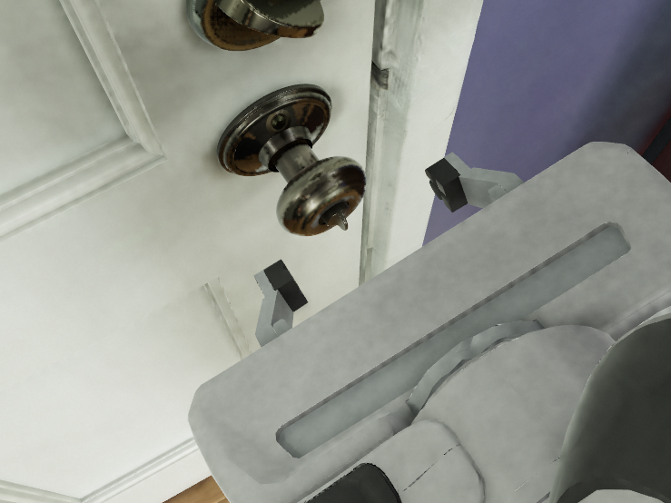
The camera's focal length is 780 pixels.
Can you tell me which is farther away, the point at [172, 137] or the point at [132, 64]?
the point at [172, 137]
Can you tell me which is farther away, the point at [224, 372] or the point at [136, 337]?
the point at [136, 337]
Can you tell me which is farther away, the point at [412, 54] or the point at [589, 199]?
the point at [412, 54]
